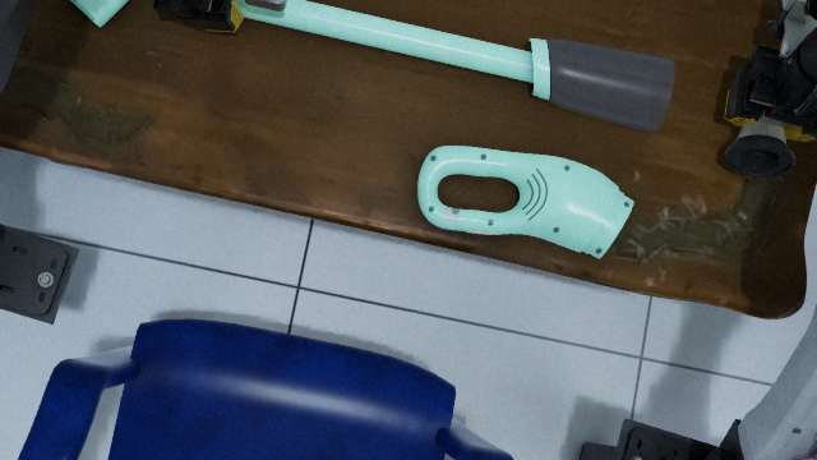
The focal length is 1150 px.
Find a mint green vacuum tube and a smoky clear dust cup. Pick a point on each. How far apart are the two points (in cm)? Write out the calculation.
Mint green vacuum tube: pixel (418, 45), depth ≈ 120.0 cm
Smoky clear dust cup: pixel (605, 74), depth ≈ 118.5 cm
Offset across the image ≈ 19.7 cm
Depth offset = 120.0 - 118.5 = 1.5 cm
Total distance = sqrt(offset across the image^2 + depth offset^2) = sqrt(19.7^2 + 1.5^2) = 19.8 cm
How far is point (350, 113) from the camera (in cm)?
122.4
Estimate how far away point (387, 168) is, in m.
1.221
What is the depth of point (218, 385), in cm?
117.3
